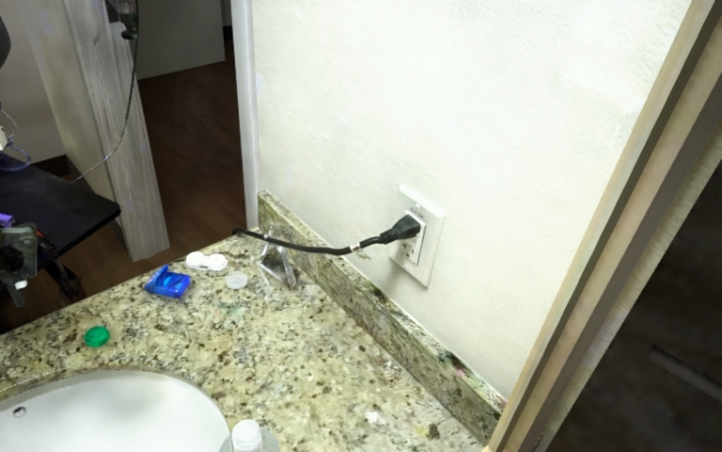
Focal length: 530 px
Camera distance of the blue floss container seen at 161,284?
Its depth is about 0.799 m.
Camera distance of the packet seen at 276,240?
Its depth is about 0.759 m.
Camera distance of the green round cap seen at 98,331?
Its depth is about 0.732 m.
Camera distance of the point at 349,275?
Its depth is about 0.759 m.
Camera distance of the point at 374,242?
Its depth is about 0.595 m.
Camera distance of the point at 24,272?
Its depth is about 0.590 m.
The point at 126,132 or the point at 383,88: which one is farther away from the camera?
The point at 126,132 sits farther back.
What's the difference between how far the point at 271,199 is and how far the point at 594,222 is from the camera?
By about 0.555 m.
